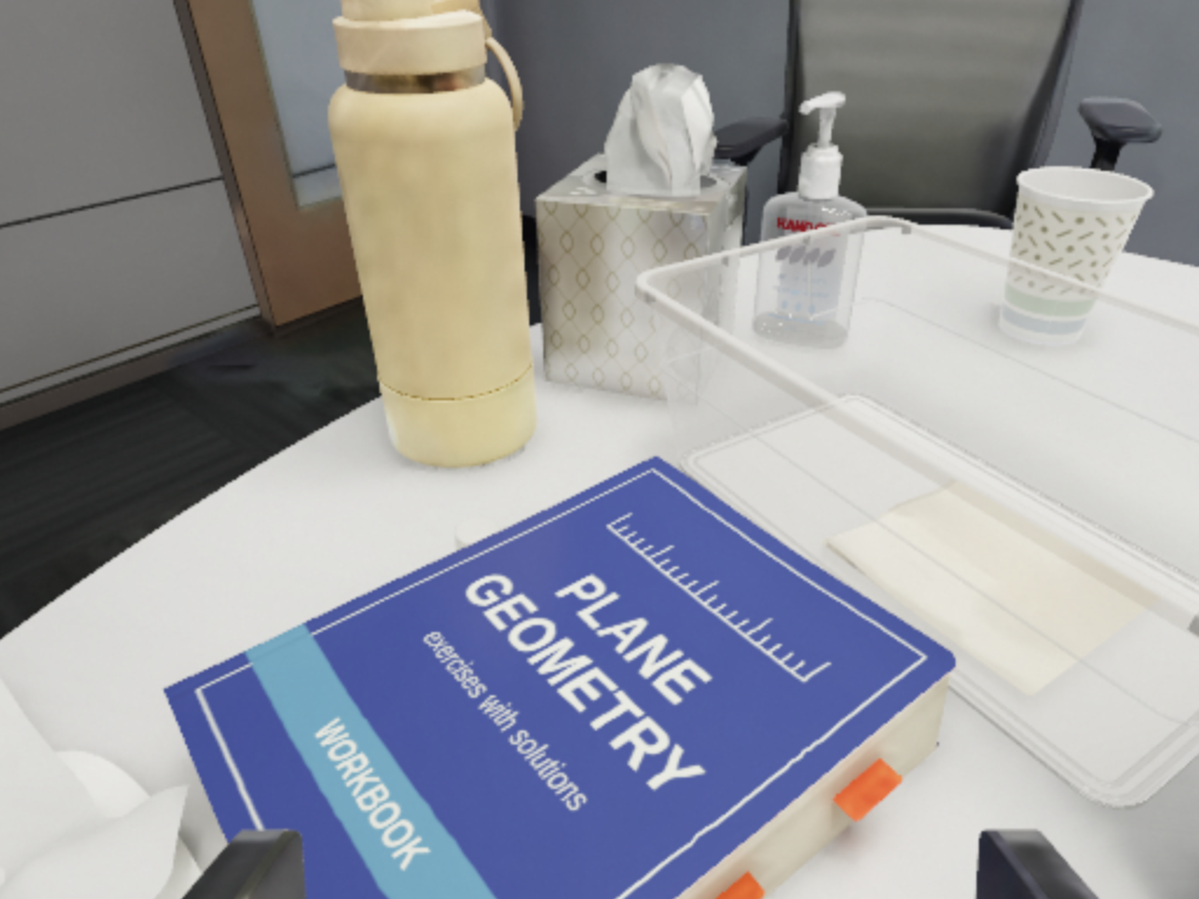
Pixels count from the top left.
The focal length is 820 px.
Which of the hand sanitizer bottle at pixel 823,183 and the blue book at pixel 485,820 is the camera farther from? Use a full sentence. Between the hand sanitizer bottle at pixel 823,183 and the blue book at pixel 485,820, the greater distance from the camera belongs to the hand sanitizer bottle.
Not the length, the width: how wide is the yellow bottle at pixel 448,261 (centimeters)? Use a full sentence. Edge to edge, the yellow bottle at pixel 448,261 spans 8.8 centimeters.
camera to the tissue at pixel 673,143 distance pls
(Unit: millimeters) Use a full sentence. The z-distance from the camera to the tissue at pixel 673,143 is 521 millimeters.
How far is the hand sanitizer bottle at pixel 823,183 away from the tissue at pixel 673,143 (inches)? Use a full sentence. The hand sanitizer bottle at pixel 823,183 and the tissue at pixel 673,143 are 4.4 inches apart.
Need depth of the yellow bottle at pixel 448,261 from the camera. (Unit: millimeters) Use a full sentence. The distance between the lens and the yellow bottle at pixel 448,261 is 420 millimeters.
